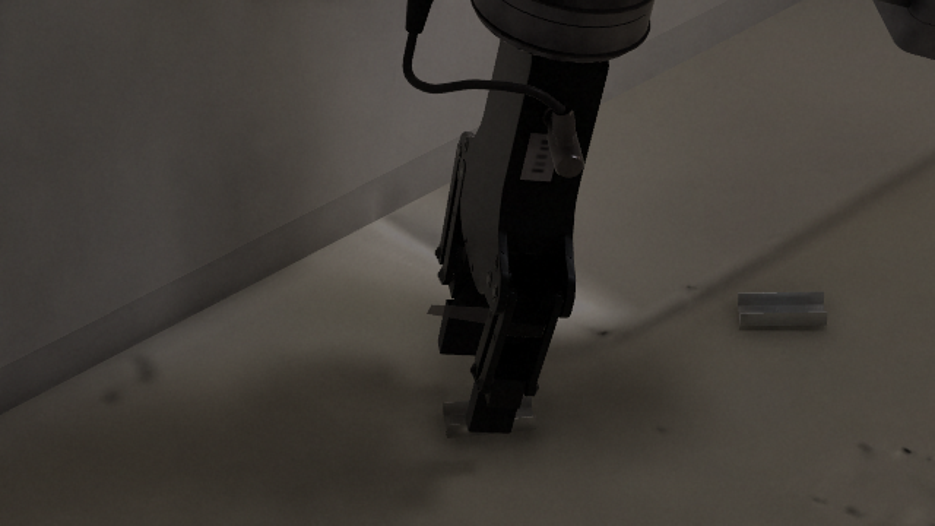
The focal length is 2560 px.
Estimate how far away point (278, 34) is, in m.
0.923
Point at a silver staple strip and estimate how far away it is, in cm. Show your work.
Position in the image: (783, 309)
Opposite edges: (738, 309), (823, 309)
Apparent size = 823 - 738 = 85 px
Real size: about 3.2 cm
Depth = focal length * real size / apparent size = 2560 * 3.2 / 85 = 96.4 cm
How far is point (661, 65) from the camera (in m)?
1.079
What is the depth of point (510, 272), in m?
0.827
